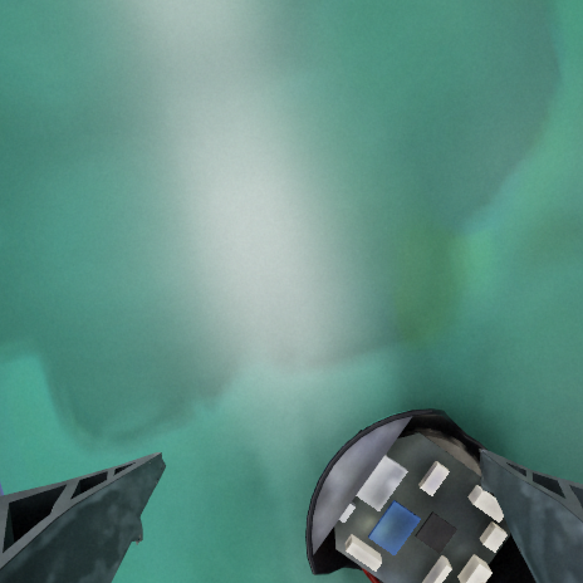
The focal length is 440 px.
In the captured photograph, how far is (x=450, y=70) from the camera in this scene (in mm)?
171

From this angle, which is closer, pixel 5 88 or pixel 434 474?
pixel 434 474

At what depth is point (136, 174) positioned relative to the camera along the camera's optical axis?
18.1 cm

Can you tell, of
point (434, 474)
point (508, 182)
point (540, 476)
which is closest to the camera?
point (540, 476)

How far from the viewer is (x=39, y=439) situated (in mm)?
182

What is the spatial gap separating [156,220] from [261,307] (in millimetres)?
54

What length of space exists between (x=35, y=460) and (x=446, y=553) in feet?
0.526

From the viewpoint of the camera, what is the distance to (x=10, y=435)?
18.3 centimetres

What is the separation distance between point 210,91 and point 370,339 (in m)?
0.116

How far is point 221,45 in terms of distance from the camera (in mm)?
179

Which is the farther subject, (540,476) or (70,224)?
(70,224)

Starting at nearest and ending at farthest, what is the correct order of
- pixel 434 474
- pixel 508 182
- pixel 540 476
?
pixel 540 476 → pixel 434 474 → pixel 508 182

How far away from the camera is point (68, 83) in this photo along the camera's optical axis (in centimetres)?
18.4

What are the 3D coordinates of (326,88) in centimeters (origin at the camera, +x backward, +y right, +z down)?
(-17.5, 1.4, -8.0)

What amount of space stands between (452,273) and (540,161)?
56 millimetres

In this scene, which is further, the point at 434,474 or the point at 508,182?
the point at 508,182

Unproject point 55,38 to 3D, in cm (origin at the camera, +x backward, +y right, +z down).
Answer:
(-18.5, -9.1, -9.8)

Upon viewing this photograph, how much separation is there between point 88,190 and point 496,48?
0.559ft

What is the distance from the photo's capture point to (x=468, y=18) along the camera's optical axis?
0.560 feet

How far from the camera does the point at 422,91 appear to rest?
0.563 ft

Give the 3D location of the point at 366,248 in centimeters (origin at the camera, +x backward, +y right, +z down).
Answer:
(-17.2, 3.0, -1.7)

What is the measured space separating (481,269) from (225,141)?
0.372ft

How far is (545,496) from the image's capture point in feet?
0.247
